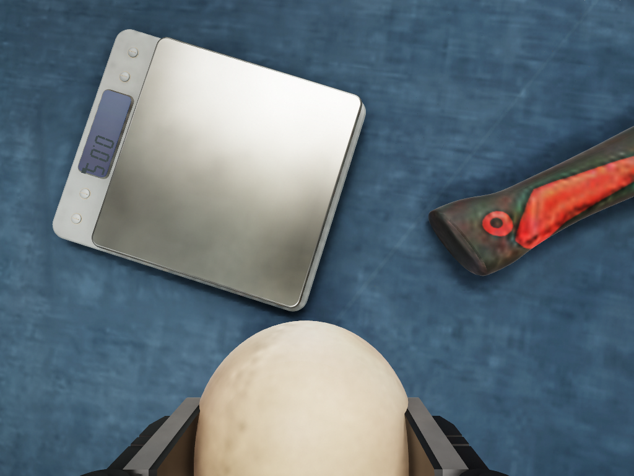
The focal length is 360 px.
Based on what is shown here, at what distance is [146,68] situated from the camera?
17.1 cm

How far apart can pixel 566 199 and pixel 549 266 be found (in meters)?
0.039

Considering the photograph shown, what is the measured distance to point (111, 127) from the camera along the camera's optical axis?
0.169 metres

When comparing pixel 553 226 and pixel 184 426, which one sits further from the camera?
pixel 553 226

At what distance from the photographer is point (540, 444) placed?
0.172 metres

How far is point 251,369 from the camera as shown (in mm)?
90

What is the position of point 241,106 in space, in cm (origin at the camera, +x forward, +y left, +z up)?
(16.2, 3.4, 5.9)

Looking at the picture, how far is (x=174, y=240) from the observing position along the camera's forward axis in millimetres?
160

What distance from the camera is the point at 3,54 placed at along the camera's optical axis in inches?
7.13

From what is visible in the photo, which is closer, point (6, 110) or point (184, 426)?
point (184, 426)

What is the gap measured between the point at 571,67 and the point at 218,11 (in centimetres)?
17.7

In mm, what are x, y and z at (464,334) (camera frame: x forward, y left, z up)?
(174, -71, -47)

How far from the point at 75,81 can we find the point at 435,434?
0.705 feet

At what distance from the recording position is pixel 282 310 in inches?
6.89

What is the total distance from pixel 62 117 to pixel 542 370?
0.869ft

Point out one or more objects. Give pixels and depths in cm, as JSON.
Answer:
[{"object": "digital scale", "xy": [251, 185], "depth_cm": 16.1}]

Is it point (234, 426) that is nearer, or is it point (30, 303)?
point (234, 426)

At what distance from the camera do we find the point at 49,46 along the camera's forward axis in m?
0.181
